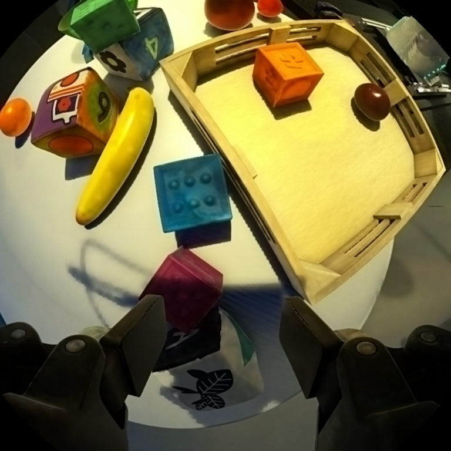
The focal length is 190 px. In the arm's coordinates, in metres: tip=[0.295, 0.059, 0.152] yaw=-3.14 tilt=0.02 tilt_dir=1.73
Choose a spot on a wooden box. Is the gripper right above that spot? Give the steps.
Wooden box: pixel (339, 177)
Where the gripper would land: (224, 257)
Offset right in the picture ≈ 0.133 m
Offset up in the picture ≈ 0.089 m
Picture right, in the arm's axes = (cos(yaw), sin(yaw)) = (cos(-3.14), sin(-3.14)) = (-1.000, -0.002)
Picture up, in the arm's axes = (-sin(yaw), cos(yaw)) = (0.002, -1.000)
Move = offset right · picture right + offset up · picture up = 0.133 · (-1.000, -0.002) + 0.089 · (0.002, -1.000) = (-0.133, -0.089) m
Target = tip + move = (0.295, 0.059) + (-0.133, -0.089) = (0.162, -0.030) m
Distance to move = √((-0.133)² + (-0.089)²) = 0.160 m
Lined up (within 0.02 m)? 0.160 ≥ 0.02, so no
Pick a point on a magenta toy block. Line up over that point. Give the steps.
Magenta toy block: pixel (192, 275)
Where the gripper would land: (224, 257)
Offset right in the picture ≈ -0.024 m
Offset up in the picture ≈ -0.003 m
Picture right, in the arm's axes = (cos(yaw), sin(yaw)) = (cos(-3.14), sin(-3.14)) = (-1.000, -0.002)
Picture up, in the arm's axes = (-sin(yaw), cos(yaw)) = (0.002, -1.000)
Move = offset right · picture right + offset up · picture up = -0.024 · (-1.000, -0.002) + (-0.003) · (0.002, -1.000) = (0.024, 0.003) m
Target = tip + move = (0.295, 0.059) + (0.024, 0.003) = (0.319, 0.062) m
Distance to move = √(0.024² + 0.003²) = 0.024 m
Already lined up (within 0.02 m)? 0.024 ≥ 0.02, so no
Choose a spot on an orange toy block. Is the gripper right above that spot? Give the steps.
Orange toy block: pixel (272, 71)
Where the gripper would land: (224, 257)
Offset right in the picture ≈ 0.048 m
Offset up in the picture ≈ 0.190 m
Picture right, in the arm's axes = (cos(yaw), sin(yaw)) = (cos(-3.14), sin(-3.14)) = (-1.000, -0.002)
Picture up, in the arm's axes = (-sin(yaw), cos(yaw)) = (0.002, -1.000)
Move = offset right · picture right + offset up · picture up = 0.048 · (-1.000, -0.002) + 0.190 · (0.002, -1.000) = (-0.048, -0.190) m
Target = tip + move = (0.295, 0.059) + (-0.048, -0.190) = (0.247, -0.131) m
Distance to move = √((-0.048)² + (-0.190)²) = 0.196 m
Lined up (within 0.02 m)? 0.196 ≥ 0.02, so no
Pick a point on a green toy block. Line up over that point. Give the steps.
Green toy block: pixel (108, 40)
Where the gripper would land: (224, 257)
Offset right in the picture ≈ -0.117 m
Offset up in the picture ≈ 0.223 m
Picture right, in the arm's axes = (cos(yaw), sin(yaw)) = (cos(-3.14), sin(-3.14)) = (-1.000, -0.002)
Picture up, in the arm's axes = (-sin(yaw), cos(yaw)) = (0.002, -1.000)
Move = offset right · picture right + offset up · picture up = -0.117 · (-1.000, -0.002) + 0.223 · (0.002, -1.000) = (0.117, -0.223) m
Target = tip + move = (0.295, 0.059) + (0.117, -0.223) = (0.412, -0.164) m
Distance to move = √(0.117² + (-0.223)²) = 0.252 m
Already lined up (within 0.02 m)? 0.252 ≥ 0.02, so no
